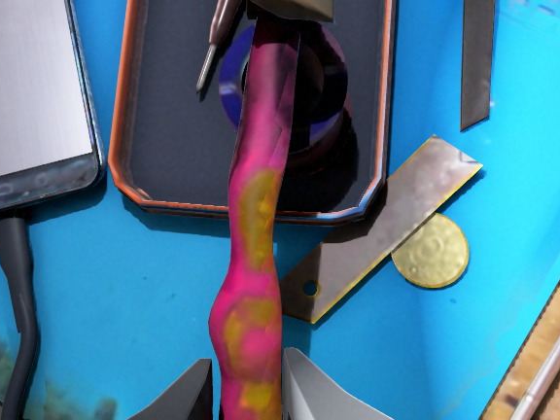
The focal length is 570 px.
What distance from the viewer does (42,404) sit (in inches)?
7.30

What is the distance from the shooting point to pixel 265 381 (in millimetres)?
117

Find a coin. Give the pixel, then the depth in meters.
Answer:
[445,261], 0.179 meters

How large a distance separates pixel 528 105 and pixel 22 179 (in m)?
0.17

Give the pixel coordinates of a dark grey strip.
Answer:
[483, 11]

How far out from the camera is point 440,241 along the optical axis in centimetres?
18.0

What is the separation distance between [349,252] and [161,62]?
9.3 centimetres

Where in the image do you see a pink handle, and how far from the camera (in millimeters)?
(252, 317), 119 millimeters

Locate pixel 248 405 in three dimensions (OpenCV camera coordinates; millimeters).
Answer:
(-7, 41, 117)

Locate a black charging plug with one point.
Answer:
(13, 266)

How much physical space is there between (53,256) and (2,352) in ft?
0.12

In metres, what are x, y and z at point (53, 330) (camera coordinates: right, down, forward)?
(-0.077, 0.041, 0.189)

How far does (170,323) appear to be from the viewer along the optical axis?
0.19 meters

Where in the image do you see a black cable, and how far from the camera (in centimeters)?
(32, 332), 18.4 centimeters

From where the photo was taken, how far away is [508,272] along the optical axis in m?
0.18

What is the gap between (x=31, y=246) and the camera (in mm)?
195

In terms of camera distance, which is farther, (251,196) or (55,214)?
(55,214)

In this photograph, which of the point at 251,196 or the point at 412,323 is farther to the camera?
the point at 412,323

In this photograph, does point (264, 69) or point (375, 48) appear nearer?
point (264, 69)

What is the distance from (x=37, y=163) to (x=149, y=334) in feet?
0.23

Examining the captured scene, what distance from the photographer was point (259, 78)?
0.433 feet

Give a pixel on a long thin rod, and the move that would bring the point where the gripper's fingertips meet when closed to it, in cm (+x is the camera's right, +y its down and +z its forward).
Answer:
(543, 386), offset (8.4, 1.5, 4.6)

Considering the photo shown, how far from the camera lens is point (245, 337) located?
119 millimetres
